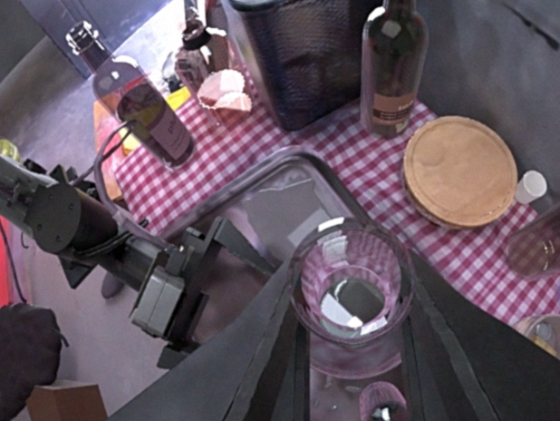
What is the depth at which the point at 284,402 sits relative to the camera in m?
0.08

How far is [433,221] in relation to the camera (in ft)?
1.28

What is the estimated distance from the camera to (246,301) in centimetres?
41.5

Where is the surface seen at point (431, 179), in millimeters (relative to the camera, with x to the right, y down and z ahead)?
(184, -38, 378)

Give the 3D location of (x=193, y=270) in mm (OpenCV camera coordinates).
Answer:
(-73, 49, 270)

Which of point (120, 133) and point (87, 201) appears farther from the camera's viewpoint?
point (120, 133)

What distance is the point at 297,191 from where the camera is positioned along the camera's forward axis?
44.8 cm

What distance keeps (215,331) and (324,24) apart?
0.39 metres

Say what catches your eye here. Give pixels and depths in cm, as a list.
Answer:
- dark glass bottle [173, 148]: 45.9 cm

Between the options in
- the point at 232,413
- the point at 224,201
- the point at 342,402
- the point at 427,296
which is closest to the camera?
the point at 232,413

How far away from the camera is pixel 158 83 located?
3.075ft

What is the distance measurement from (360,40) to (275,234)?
27.3 cm

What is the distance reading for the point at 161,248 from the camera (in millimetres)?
228

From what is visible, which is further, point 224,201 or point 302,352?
point 224,201

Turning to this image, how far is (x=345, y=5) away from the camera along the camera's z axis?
12.43 inches

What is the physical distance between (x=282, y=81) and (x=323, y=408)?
1.299 feet

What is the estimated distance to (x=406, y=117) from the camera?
1.340 feet
